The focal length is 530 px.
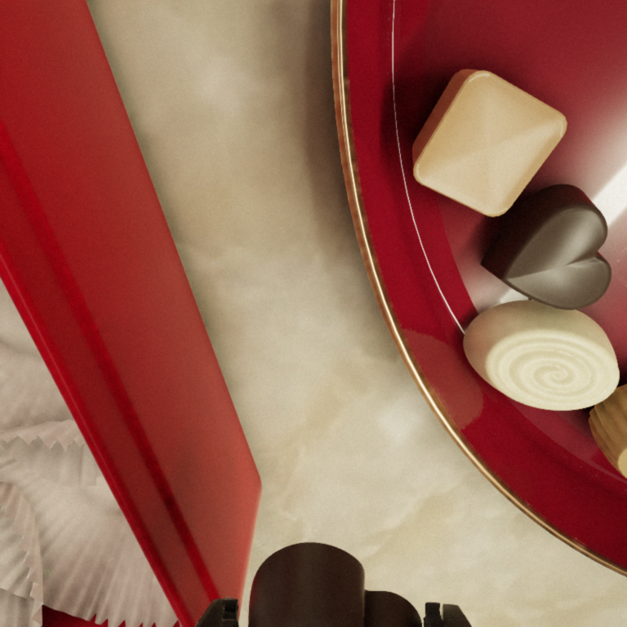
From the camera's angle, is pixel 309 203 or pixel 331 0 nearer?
pixel 331 0

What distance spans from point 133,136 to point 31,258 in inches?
2.13

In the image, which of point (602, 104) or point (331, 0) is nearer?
point (331, 0)

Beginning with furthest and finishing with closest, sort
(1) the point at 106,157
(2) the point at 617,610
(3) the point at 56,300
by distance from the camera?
(2) the point at 617,610 > (1) the point at 106,157 > (3) the point at 56,300

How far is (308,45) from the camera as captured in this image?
0.116 meters

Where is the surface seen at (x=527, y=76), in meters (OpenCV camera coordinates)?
(0.046, -0.051, 0.113)

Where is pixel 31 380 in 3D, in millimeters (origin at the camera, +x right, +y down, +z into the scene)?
(-76, 18, 142)

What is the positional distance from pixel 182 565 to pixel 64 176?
0.078 meters

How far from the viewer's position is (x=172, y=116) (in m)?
0.124

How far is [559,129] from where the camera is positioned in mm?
103

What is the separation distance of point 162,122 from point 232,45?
2.4 cm

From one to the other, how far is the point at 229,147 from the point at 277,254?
2.9cm

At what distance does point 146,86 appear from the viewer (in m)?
0.121

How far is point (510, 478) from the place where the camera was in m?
0.131

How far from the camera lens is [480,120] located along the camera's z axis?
4.01 inches

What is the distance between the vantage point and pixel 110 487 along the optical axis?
0.091 meters

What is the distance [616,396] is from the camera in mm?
135
